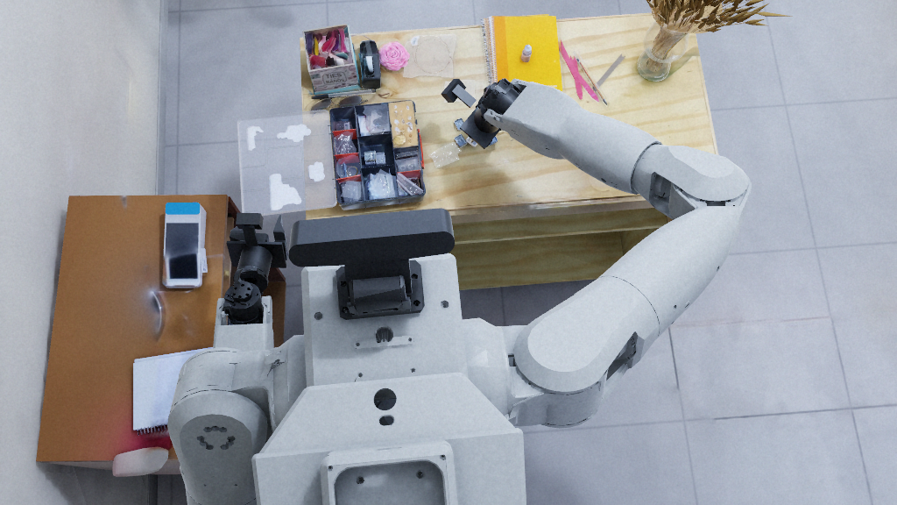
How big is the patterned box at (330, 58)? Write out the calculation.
Actual size: about 13.7 cm
Opposite edges: (325, 27), (336, 91)
Size in pixels = sqrt((336 - 325)^2 + (91 - 27)^2) = 65 px
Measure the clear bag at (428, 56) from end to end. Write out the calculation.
Actual size: about 9.6 cm
Opposite edges: (409, 56), (452, 56)
Size in pixels = 452 - 409 = 43 px
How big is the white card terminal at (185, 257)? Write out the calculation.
Actual size: about 18.9 cm
Opposite edges: (184, 287), (187, 202)
Size in pixels = sqrt((187 - 184)^2 + (287 - 202)^2) = 85 px
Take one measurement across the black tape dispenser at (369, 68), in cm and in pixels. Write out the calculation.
Actual size: about 10.6 cm
Opposite edges: (367, 40), (372, 89)
Size in pixels = sqrt((372 - 367)^2 + (89 - 40)^2) = 49 px
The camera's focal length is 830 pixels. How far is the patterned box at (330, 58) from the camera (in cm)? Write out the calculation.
Depth = focal length * actual size / size in pixels = 830 * 13.7 / 65 = 174.9 cm
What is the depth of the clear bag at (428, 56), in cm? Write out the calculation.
Depth = focal length * actual size / size in pixels = 830 * 9.6 / 43 = 185.3 cm
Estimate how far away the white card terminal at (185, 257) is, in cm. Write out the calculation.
Depth = focal length * actual size / size in pixels = 830 * 18.9 / 85 = 184.6 cm
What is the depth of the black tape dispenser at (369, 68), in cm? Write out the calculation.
Depth = focal length * actual size / size in pixels = 830 * 10.6 / 49 = 179.6 cm
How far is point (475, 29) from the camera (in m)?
1.88
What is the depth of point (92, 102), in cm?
219.9
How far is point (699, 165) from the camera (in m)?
1.26
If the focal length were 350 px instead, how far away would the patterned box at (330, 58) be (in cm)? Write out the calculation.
Depth = focal length * actual size / size in pixels = 350 * 13.7 / 65 = 73.8 cm
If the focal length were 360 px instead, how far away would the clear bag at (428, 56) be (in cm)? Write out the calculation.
Depth = focal length * actual size / size in pixels = 360 * 9.6 / 43 = 80.4 cm
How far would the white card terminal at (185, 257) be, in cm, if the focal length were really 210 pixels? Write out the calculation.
Depth = focal length * actual size / size in pixels = 210 * 18.9 / 85 = 46.7 cm
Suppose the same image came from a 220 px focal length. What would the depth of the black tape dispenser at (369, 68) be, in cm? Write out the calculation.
Depth = focal length * actual size / size in pixels = 220 * 10.6 / 49 = 47.6 cm
